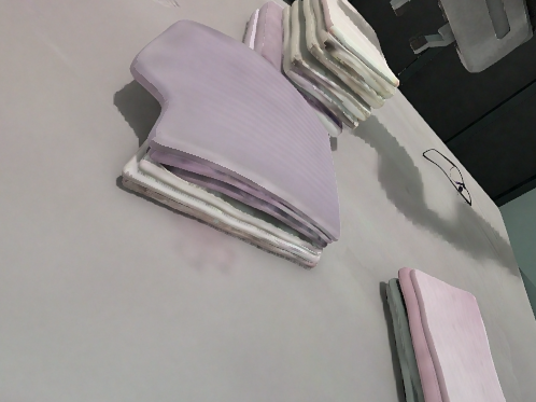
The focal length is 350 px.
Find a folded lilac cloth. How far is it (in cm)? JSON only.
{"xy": [247, 155], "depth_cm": 22.6}
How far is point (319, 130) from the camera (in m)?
0.321
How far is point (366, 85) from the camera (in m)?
0.381
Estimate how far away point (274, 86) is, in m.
0.287
